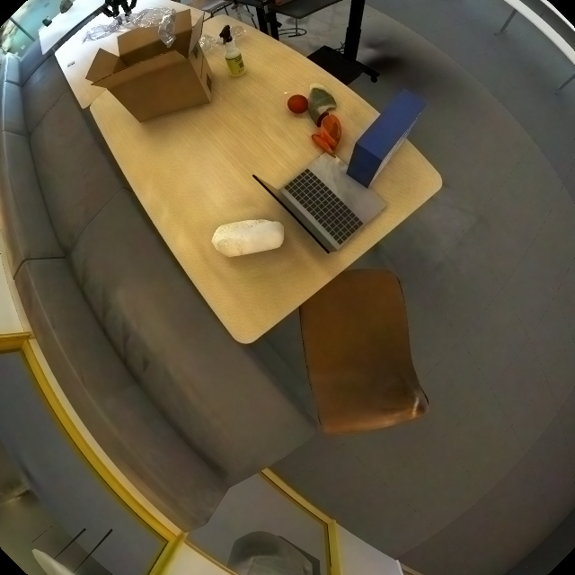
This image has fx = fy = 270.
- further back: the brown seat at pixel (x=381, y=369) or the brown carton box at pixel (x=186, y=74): The brown seat.
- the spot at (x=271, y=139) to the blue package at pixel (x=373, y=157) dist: 15.4 inches.
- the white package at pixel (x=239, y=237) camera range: 28.6 inches.
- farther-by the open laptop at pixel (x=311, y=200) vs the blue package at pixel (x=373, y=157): 7.0 inches.
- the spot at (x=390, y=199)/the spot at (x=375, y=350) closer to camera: The spot at (x=390, y=199).
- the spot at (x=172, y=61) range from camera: 23.0 inches.
